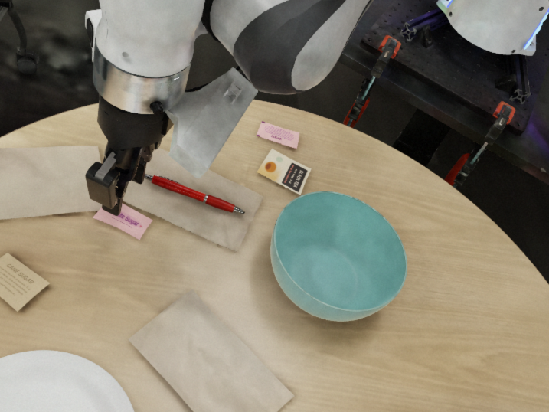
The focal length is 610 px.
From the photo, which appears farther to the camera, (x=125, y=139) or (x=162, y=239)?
(x=162, y=239)

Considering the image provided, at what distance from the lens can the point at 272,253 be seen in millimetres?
713

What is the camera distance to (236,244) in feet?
2.525

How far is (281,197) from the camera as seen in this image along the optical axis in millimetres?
844

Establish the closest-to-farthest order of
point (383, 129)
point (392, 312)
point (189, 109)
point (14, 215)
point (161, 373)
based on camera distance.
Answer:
point (189, 109), point (161, 373), point (14, 215), point (392, 312), point (383, 129)

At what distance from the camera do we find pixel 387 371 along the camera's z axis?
0.722 m

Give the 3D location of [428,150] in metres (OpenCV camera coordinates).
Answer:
(0.284, -0.102, 1.120)

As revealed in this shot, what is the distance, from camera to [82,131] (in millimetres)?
817

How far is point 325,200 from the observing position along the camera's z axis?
78.7cm

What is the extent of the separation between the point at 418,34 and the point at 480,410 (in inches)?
24.66

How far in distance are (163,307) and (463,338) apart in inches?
15.14

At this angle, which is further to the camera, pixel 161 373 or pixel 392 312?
pixel 392 312

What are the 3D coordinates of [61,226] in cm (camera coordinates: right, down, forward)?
(-25.0, 2.4, 72.0)

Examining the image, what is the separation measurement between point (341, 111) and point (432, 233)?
1.315m

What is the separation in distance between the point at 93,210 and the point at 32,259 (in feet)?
0.307

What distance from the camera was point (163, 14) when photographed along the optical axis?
48.6 cm

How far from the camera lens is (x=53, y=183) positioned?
2.460 feet
